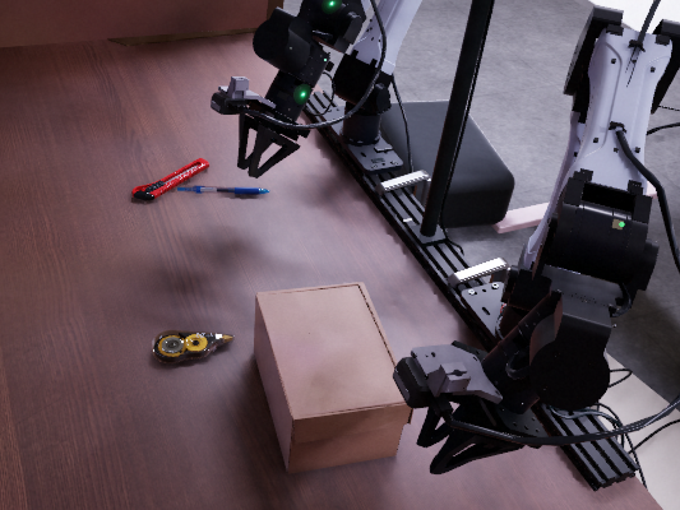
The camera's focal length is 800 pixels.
Operator: Find out if the brown cardboard container near <329, 402> is farther than 60 cm from the camera
Robot: yes
Operator: Which is closer: the red utility knife near <166, 186>, pixel <221, 349>?
Robot: Going with pixel <221, 349>.
Operator: Can you measure the red utility knife near <166, 186> to pixel <428, 208>? [cm] No need to be exact.
Robot: Estimated: 41 cm.
Operator: camera to pixel <586, 449> distance pls
[cm] No need to be exact.
Robot: Depth: 95 cm.
Operator: What's the depth to the blue pen near <248, 191>? [cm] No need to be exact.
Robot: I'd say 128 cm.
Operator: Please report the distance between the lens and pixel <428, 208>. [cm] No need to be exact.
Robot: The camera is 118 cm from pixel <428, 208>.
Operator: Give me the direct distance from the blue pen near <248, 191> to the brown cardboard container near <329, 402>. [cm] No need to be exact.
Robot: I get 51 cm.
Operator: Is pixel <334, 412> nearer the camera than pixel <160, 323>, or is it the reverse?
Robot: Pixel <334, 412> is nearer.
